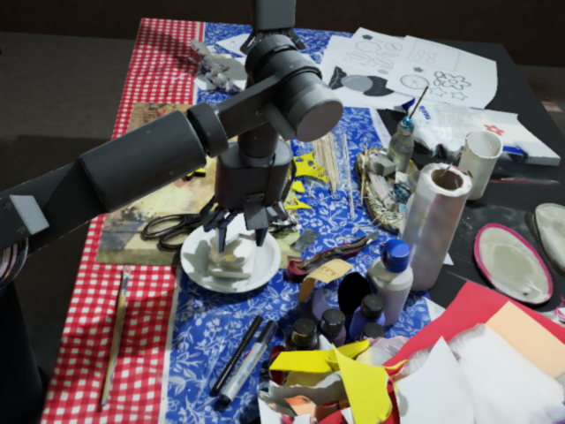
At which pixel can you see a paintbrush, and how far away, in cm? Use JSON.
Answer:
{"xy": [125, 271], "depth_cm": 94.0}

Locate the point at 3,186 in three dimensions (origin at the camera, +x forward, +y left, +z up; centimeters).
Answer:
(217.8, 97.1, 8.8)

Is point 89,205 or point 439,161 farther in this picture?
point 439,161

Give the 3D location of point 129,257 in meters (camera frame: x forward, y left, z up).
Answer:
(0.970, 0.238, -0.071)

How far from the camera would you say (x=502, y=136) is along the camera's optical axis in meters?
1.274

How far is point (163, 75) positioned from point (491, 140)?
0.712 meters

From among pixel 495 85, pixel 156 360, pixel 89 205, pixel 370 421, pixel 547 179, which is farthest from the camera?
pixel 495 85

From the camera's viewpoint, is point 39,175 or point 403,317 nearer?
point 403,317

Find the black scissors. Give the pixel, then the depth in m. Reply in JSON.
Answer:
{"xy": [169, 232], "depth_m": 1.005}

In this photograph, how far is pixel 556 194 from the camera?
120.8cm

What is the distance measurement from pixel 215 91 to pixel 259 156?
68.0 centimetres

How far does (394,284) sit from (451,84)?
0.773m

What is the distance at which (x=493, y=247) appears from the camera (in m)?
1.060

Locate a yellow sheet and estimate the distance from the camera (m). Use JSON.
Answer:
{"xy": [308, 364], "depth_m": 0.765}

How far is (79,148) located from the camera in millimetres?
2380

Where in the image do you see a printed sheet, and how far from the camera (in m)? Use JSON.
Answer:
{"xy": [341, 69], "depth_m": 1.488}

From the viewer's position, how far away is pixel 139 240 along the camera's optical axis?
3.279ft

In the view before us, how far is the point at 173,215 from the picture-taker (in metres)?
1.036

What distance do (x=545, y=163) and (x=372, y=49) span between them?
1.750 ft

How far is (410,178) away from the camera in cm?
113.7

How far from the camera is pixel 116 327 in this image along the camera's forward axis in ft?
2.823
